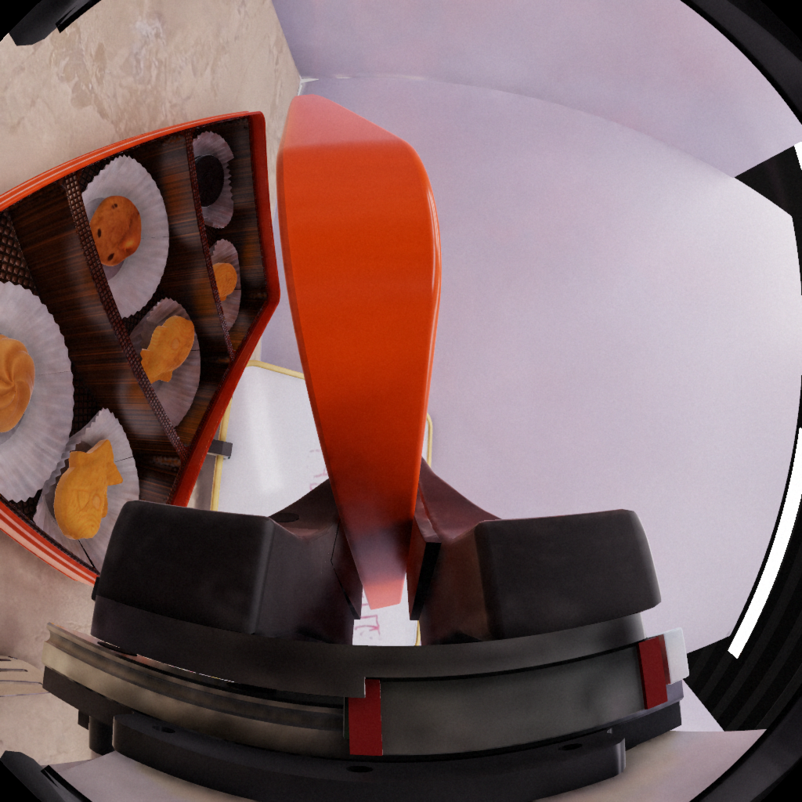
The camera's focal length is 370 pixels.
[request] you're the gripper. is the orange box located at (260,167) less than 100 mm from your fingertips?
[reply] no
